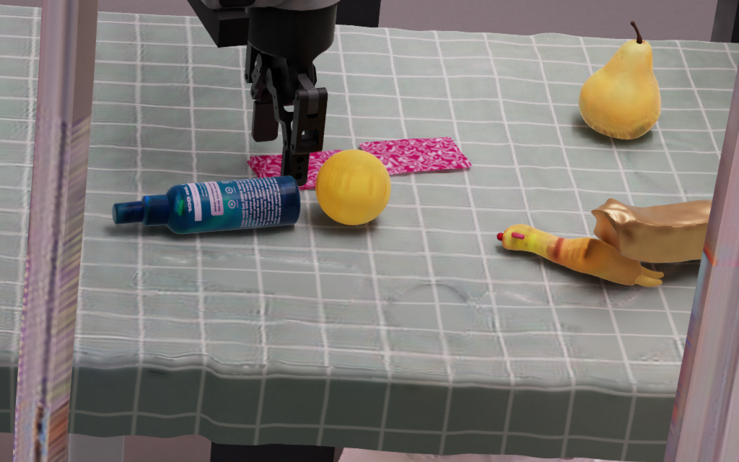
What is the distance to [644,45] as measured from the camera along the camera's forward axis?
2.305 meters

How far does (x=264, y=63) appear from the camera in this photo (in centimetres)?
216.0

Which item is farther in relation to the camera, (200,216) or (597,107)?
(597,107)

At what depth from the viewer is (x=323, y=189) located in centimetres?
212.8

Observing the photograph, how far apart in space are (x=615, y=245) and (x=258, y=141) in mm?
343

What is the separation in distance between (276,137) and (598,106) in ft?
0.967

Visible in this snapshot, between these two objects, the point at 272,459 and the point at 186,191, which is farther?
the point at 272,459

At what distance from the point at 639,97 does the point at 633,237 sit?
258mm

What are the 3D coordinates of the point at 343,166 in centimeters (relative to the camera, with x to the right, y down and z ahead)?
(-2.2, -5.3, 212.3)

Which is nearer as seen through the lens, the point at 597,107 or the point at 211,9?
the point at 211,9

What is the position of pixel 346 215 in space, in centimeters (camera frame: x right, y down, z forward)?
(-1.9, -1.3, 212.8)

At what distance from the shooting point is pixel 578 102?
2.330m

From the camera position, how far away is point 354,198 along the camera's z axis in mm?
2118

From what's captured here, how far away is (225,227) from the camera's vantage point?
211.6 centimetres

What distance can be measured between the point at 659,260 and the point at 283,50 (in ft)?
1.155

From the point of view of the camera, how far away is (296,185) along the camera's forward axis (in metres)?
2.127

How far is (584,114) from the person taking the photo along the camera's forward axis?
7.615ft
